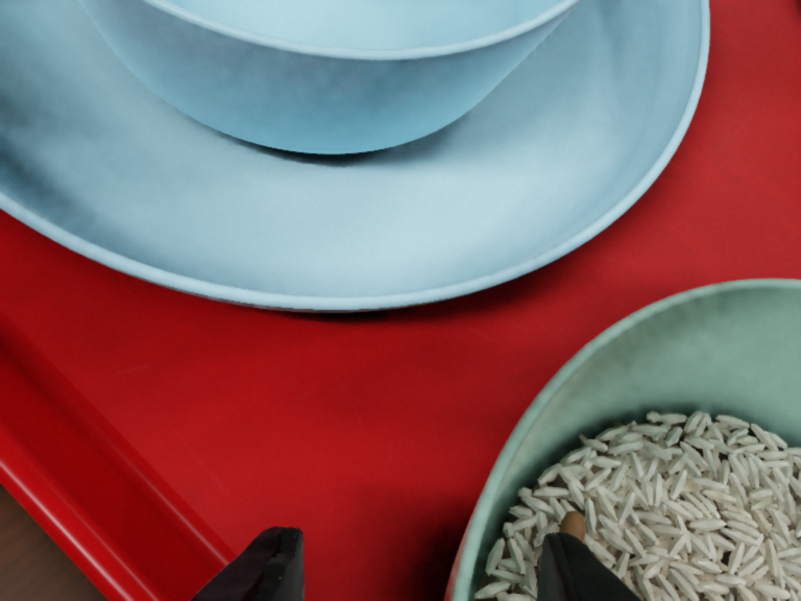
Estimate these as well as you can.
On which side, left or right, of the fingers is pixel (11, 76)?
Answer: Left, no doubt.
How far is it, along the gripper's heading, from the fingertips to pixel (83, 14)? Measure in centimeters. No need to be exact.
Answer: Approx. 10 cm.
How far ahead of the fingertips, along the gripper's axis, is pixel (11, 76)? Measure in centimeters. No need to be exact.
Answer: Still 8 cm.
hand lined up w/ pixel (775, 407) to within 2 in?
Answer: No.
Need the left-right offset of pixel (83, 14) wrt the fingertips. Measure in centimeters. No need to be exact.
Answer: It comes to 7 cm to the left.
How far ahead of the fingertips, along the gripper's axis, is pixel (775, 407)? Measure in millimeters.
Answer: Around 52 mm forward.
